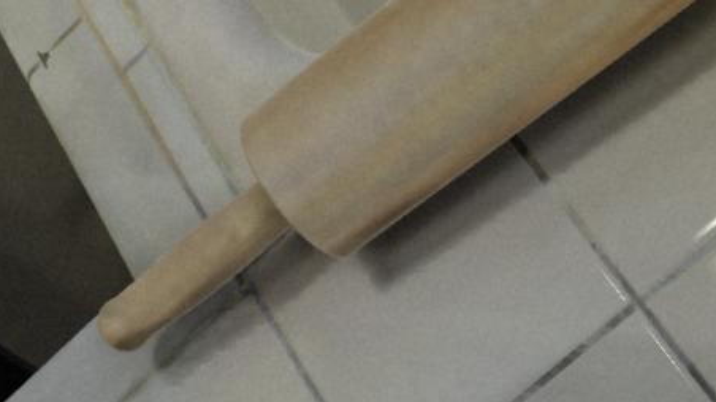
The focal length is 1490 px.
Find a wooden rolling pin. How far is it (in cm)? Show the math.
Location: (373, 168)
Endpoints: (317, 58), (422, 202)
Apparent span = sqrt((422 - 317)^2 + (202 - 58)^2) = 178 px
Real span: about 5.9 cm
Distance = focal length * real span / apparent span = 1490 * 5.9 / 178 = 49.4 cm
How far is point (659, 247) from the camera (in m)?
0.476
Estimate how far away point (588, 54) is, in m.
0.466
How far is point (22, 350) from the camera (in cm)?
185.7
